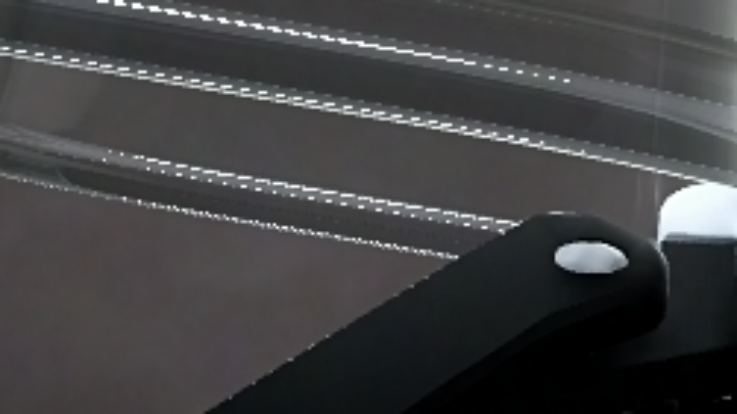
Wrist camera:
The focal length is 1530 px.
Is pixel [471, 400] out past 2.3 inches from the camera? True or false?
true

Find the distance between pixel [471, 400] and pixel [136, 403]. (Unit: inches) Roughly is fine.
14

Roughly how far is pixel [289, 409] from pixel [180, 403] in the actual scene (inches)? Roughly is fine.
14

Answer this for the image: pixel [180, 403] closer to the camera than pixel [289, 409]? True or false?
false

